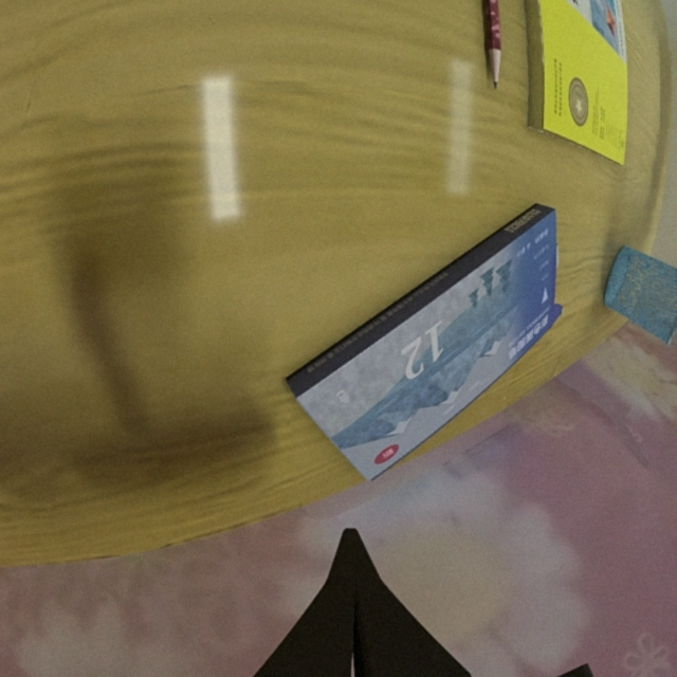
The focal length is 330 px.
Operator: What's the camera's distance to the point at (49, 256) in millimeters? Leave out the unit.
Robot: 79
Operator: What distance separates the blue pencil box seen at (385, 421) from the camera in millimeters? Leave out the unit.
Robot: 175
Operator: Tell me the distance from the viewpoint to the blue pencil cup seen at (656, 264). Give it in millimeters. Leave out the unit.
Robot: 239
Operator: From the camera, how far is the red pencil seen at (492, 26) in millimeters? Leave out the unit.
Robot: 96
